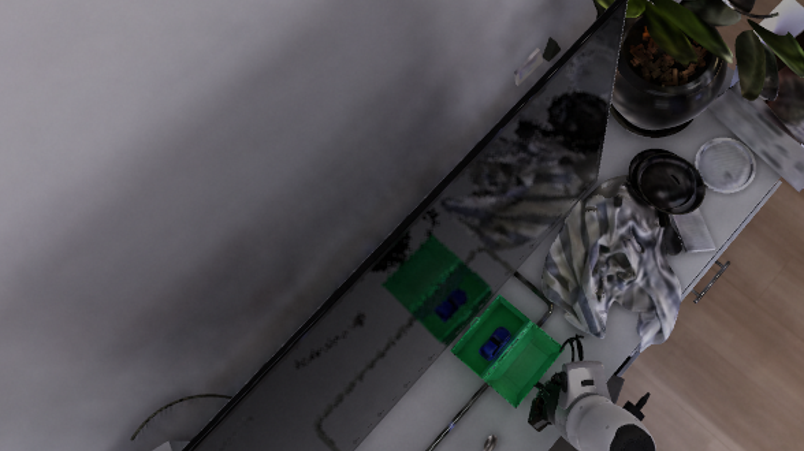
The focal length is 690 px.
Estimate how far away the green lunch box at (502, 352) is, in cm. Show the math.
True size: about 13.4 cm
Edges: (482, 378), (530, 320)
Apparent size = sqrt((530 - 482)^2 + (378 - 320)^2) = 75 px
Depth = focal length * true size / apparent size = 690 * 13.4 / 75 = 123.3 cm
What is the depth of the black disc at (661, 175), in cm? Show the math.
True size: about 15.7 cm
Edges: (643, 150), (689, 213)
Apparent size = sqrt((689 - 643)^2 + (213 - 150)^2) = 78 px
Depth = focal length * true size / apparent size = 690 * 15.7 / 78 = 138.9 cm
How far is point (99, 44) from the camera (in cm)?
65.9
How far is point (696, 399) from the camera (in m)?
1.822
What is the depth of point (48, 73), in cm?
63.8
